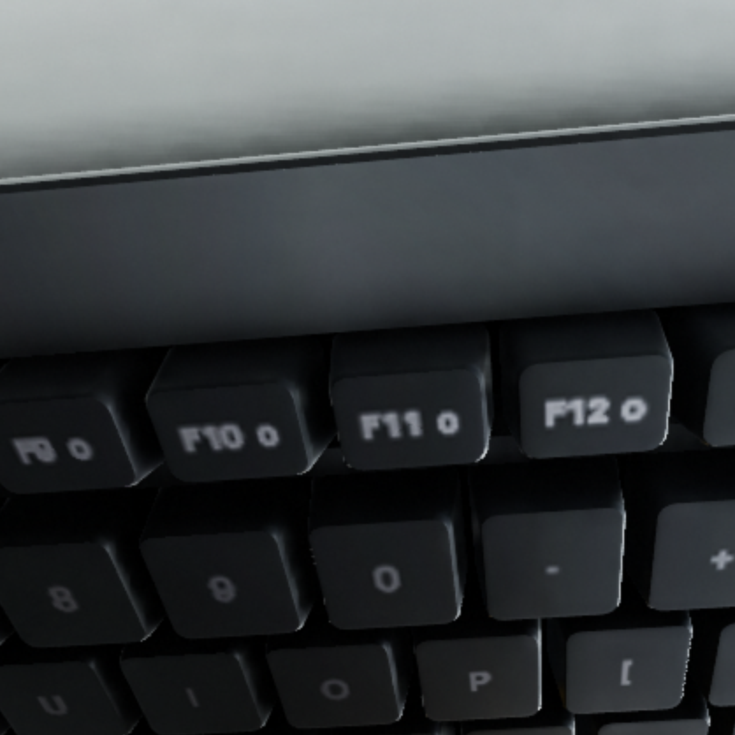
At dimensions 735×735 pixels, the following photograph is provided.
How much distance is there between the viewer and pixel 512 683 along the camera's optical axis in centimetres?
7.6

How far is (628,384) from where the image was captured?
56mm

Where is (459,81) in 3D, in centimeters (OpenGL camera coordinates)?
(1.1, 2.9, -7.1)

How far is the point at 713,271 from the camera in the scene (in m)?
0.06

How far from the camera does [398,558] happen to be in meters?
0.07

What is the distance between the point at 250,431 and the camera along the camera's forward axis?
64 mm

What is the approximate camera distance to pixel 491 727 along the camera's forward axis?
0.08m

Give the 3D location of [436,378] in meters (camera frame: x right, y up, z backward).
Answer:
(0.008, -0.002, -0.059)

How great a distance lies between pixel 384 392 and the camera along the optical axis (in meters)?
0.06

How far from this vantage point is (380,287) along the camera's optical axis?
6.4cm

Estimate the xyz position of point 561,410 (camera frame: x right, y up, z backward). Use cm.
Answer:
(2.0, -0.5, -5.8)

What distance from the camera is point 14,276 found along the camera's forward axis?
0.227 ft
